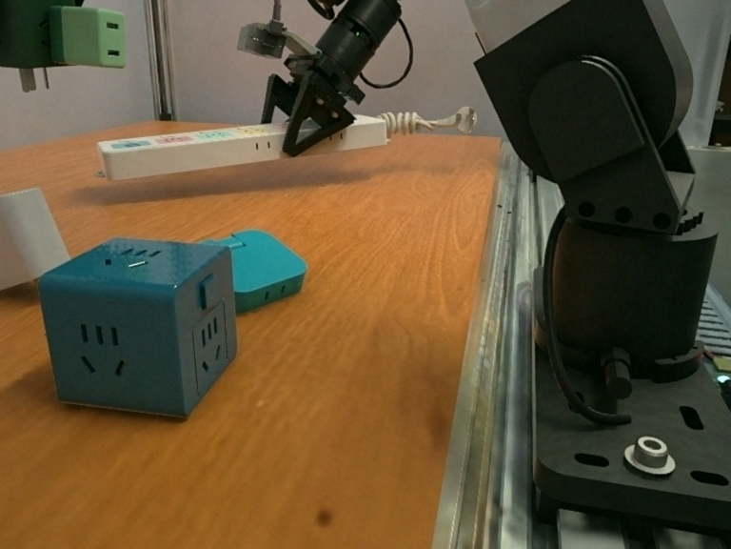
Between the surface at column 711, row 26 and the white power strip near column 115, row 157, the distance is 38.3 inches.
Of the two, the light green plug near column 97, row 38 and the white power strip near column 115, row 157, the farther is the white power strip.
Between the surface at column 154, row 201 and the blue plug near column 119, row 313, the greater distance from the camera belongs to the surface at column 154, row 201.
The distance from the surface at column 251, row 91 to the light green plug near column 97, row 38 is 33.3 inches.
The depth of the surface at column 153, row 373 is 9.8 inches.
The surface at column 609, row 343 sits 9.8 inches from the camera.
Of the surface at column 711, row 26 and the surface at column 51, row 253, the one nearer the lens is the surface at column 51, row 253.
As the crow flies, the blue plug near column 119, row 313 to the surface at column 125, row 428 is 1.9 inches.
